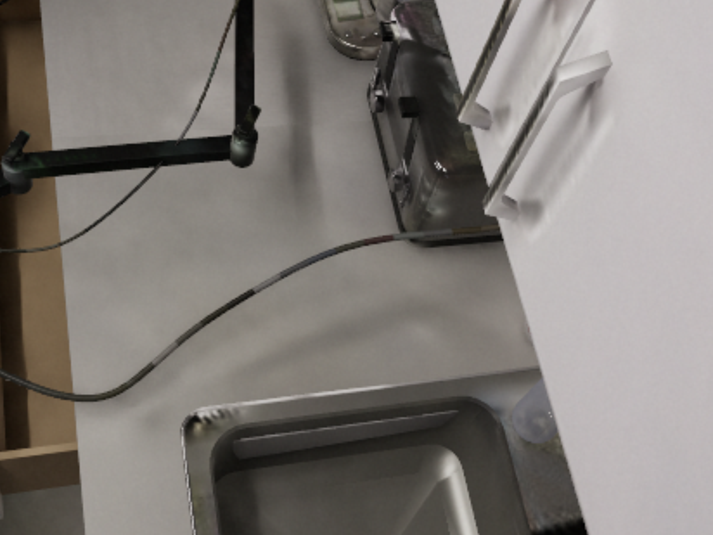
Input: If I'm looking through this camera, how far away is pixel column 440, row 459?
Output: Pixel column 440, row 459 sits about 144 cm away.
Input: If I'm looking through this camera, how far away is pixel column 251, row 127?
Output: Pixel column 251, row 127 sits about 113 cm away.
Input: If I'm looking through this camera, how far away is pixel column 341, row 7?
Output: Pixel column 341, row 7 sits about 152 cm away.
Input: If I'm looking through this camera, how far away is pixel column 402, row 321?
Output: Pixel column 402, row 321 sits about 133 cm away.
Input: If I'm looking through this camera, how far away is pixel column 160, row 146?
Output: Pixel column 160, row 146 sits about 115 cm away.
